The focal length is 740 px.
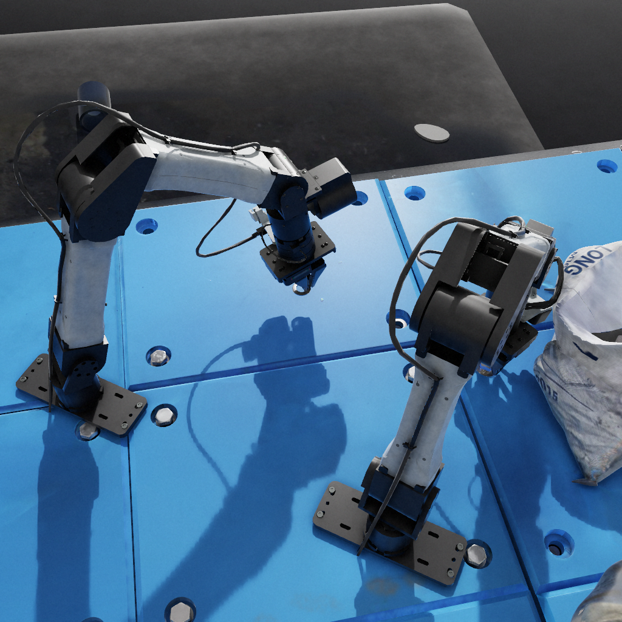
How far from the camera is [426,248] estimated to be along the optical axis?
1311 millimetres

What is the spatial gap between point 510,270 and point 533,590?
47.5 centimetres

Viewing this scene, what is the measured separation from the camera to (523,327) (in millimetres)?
1072

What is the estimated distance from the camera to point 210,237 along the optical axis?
1326mm

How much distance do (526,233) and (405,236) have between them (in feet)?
1.51

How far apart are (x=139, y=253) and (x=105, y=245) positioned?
0.42 meters

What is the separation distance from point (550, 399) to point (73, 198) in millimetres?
706

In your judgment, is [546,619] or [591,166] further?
[591,166]

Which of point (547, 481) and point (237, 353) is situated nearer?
point (547, 481)

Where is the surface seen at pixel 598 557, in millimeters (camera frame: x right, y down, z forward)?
(377, 324, 972)

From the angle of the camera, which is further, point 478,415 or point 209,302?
point 209,302

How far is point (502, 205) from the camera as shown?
1377 millimetres

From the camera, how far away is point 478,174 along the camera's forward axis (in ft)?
4.69

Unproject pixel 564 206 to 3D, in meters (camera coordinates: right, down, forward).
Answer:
(0.471, -0.194, 1.376)

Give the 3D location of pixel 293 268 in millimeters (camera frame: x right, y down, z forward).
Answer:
(-26, -63, 1105)

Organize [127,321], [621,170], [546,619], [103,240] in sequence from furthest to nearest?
[621,170]
[127,321]
[546,619]
[103,240]

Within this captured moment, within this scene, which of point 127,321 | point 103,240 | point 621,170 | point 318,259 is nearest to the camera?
point 103,240

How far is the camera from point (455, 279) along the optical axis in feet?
2.40

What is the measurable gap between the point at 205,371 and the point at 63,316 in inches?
10.10

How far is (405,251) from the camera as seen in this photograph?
132.1 centimetres

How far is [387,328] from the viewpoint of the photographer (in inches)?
47.32

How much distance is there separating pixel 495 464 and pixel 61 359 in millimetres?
621

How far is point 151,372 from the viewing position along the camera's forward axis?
114.9 cm
